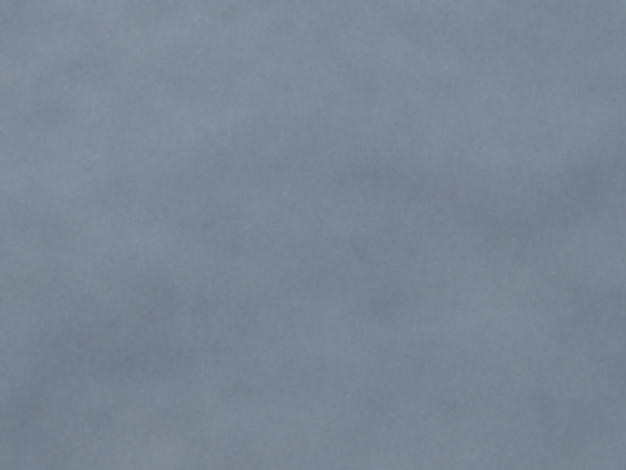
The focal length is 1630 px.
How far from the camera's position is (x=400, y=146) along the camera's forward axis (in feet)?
0.563

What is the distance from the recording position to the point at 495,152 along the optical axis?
169 mm

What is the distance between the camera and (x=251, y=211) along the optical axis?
0.552 ft

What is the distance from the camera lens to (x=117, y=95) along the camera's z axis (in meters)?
0.185

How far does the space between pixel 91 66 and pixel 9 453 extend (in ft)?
0.181

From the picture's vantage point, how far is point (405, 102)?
0.578 ft

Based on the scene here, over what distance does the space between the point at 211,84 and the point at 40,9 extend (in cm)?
2.8

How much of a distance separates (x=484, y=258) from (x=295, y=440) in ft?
0.089

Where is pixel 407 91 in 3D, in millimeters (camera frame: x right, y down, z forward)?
(10, -16, 177)

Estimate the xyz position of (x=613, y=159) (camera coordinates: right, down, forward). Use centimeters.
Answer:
(3.1, -0.8, 16.5)

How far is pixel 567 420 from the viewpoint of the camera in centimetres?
14.3

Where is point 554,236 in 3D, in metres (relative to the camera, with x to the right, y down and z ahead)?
(0.024, 0.000, 0.159)

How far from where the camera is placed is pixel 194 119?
0.180 m

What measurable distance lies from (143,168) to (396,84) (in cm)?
2.9

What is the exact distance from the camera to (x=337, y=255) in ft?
0.531

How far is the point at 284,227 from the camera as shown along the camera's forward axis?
0.544 feet
